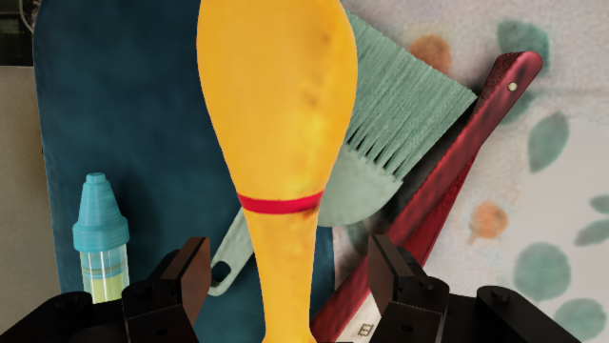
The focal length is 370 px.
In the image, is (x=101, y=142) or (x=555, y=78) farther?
(x=101, y=142)

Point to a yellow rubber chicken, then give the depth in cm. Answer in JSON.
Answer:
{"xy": [288, 141], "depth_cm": 14.8}

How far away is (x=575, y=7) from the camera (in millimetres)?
190

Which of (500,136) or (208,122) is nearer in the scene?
(500,136)

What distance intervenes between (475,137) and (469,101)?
2.0cm

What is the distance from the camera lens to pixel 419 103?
19.6cm

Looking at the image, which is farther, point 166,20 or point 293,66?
point 166,20

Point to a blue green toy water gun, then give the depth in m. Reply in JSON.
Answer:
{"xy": [102, 231], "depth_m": 0.223}

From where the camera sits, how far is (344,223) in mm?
219

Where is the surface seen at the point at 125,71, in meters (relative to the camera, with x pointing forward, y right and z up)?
(0.230, -0.111, 0.061)

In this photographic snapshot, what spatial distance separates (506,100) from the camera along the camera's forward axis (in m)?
0.181

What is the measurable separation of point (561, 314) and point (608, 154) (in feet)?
0.324

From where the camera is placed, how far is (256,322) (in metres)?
0.255

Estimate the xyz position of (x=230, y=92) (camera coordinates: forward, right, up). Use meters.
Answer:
(0.146, -0.029, 0.031)

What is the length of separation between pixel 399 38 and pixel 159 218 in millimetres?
187

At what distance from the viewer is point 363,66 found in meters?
0.197

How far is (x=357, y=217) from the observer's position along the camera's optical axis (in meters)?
0.217

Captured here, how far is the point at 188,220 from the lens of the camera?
24.5 centimetres

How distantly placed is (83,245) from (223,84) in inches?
5.83
